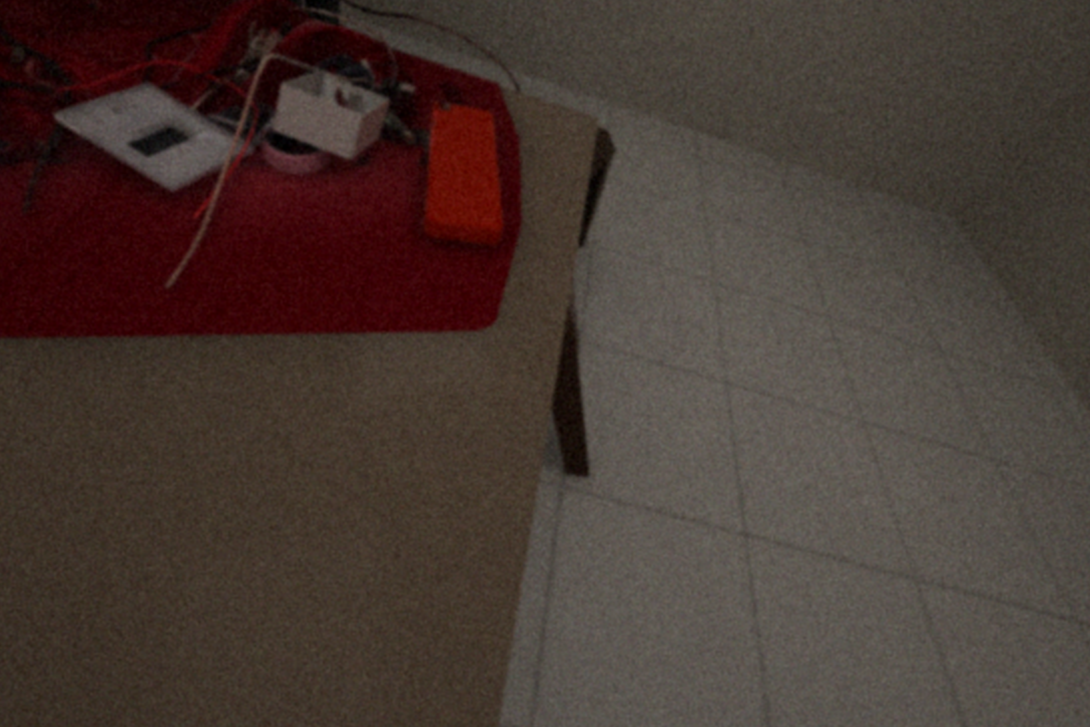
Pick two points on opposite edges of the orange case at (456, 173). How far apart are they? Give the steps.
Actual span ≈ 7.7 cm
Edges: (427, 173), (498, 173)
Span in the image = 498 − 427 = 71 px
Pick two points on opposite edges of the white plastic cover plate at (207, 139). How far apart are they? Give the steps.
Actual span ≈ 13.0 cm
Edges: (97, 98), (214, 170)
Span in the image = √((214 − 97)² + (170 − 98)²) = 137 px
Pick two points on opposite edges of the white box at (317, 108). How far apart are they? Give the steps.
Actual span ≈ 10.8 cm
Edges: (278, 94), (380, 132)
Span in the image = √((380 − 278)² + (132 − 94)²) = 109 px
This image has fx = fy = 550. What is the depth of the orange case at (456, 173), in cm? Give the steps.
Depth = focal length × actual span ÷ span in the image = 550 × 7.7 ÷ 71 = 59.6 cm
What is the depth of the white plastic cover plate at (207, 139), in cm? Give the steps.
Depth = focal length × actual span ÷ span in the image = 550 × 13.0 ÷ 137 = 52.2 cm
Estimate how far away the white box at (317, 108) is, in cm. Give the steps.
Depth = focal length × actual span ÷ span in the image = 550 × 10.8 ÷ 109 = 54.5 cm
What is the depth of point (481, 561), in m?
0.343
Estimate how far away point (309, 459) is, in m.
0.358
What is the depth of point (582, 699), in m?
0.975
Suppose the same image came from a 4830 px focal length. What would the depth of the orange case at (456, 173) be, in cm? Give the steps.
Depth = focal length × actual span ÷ span in the image = 4830 × 7.7 ÷ 71 = 523.8 cm
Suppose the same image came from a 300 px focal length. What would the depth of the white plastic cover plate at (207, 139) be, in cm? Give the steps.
Depth = focal length × actual span ÷ span in the image = 300 × 13.0 ÷ 137 = 28.5 cm
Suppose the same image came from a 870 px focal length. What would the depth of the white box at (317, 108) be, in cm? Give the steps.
Depth = focal length × actual span ÷ span in the image = 870 × 10.8 ÷ 109 = 86.2 cm
